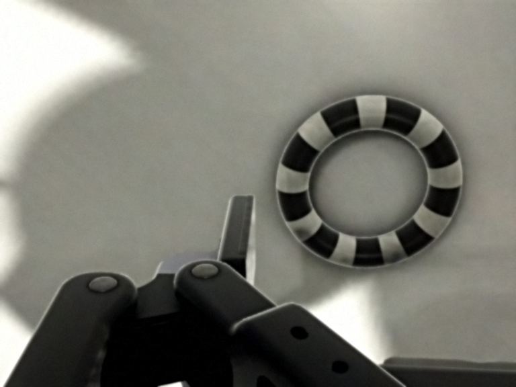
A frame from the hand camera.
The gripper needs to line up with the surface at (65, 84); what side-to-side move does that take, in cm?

10.5 cm left, approximately.

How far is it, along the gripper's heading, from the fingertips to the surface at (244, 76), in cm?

About 3.7 cm, forward only.

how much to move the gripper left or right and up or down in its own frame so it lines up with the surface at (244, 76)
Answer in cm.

It's 4.7 cm left and 3.2 cm up in the gripper's frame.

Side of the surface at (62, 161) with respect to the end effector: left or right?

Should be left.

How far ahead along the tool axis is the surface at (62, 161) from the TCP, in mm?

Looks like 36 mm.

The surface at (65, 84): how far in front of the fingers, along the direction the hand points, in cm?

Roughly 3.6 cm ahead of the tips.

